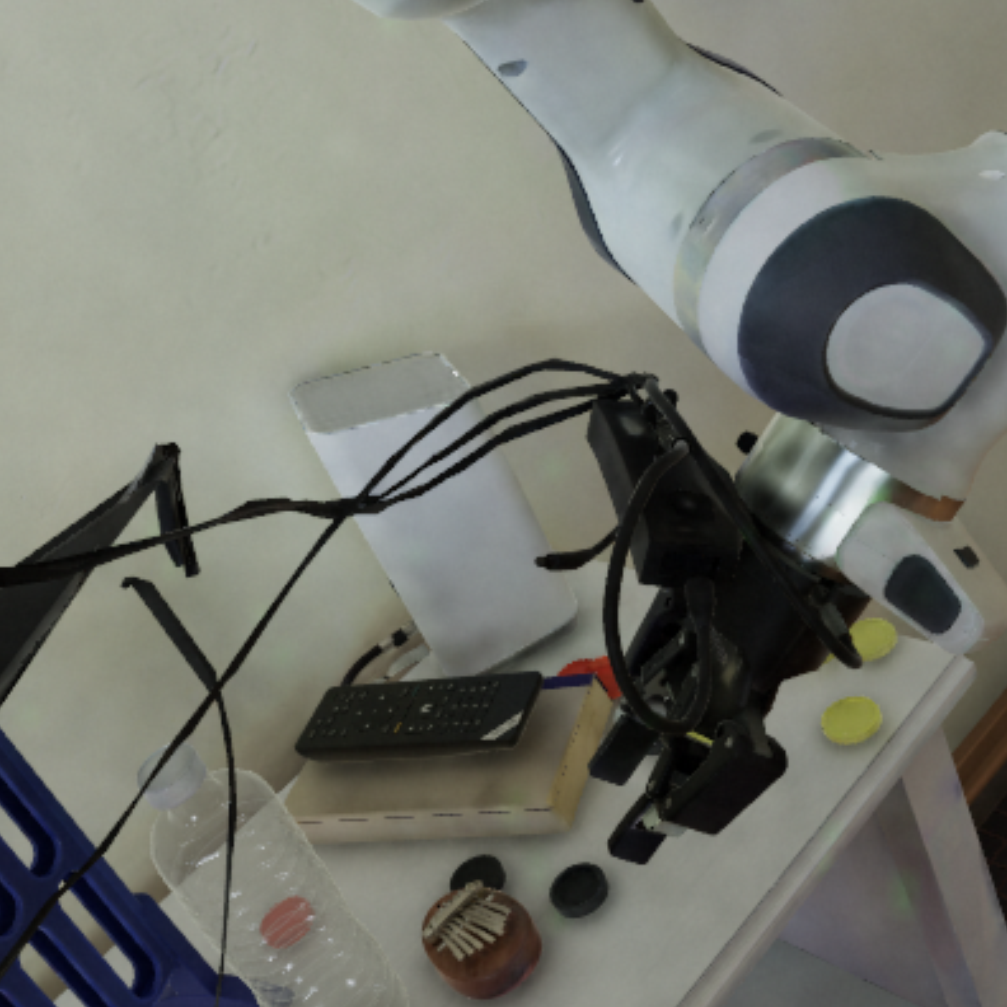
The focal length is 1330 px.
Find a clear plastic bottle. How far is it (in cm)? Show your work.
Position in the image: (314, 972)
Opposite edges: (229, 968), (340, 893)
Size in the image = sqrt((340 - 229)^2 + (968 - 893)^2) = 134 px
Physical size ≈ 6.0 cm
Depth = focal length * physical size / size in the image = 1330 * 6.0 / 134 = 59.6 cm
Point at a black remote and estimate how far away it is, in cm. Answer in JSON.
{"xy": [397, 733], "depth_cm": 79.7}
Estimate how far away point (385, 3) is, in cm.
36.2
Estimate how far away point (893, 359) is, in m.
0.475
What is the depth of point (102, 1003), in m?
0.678
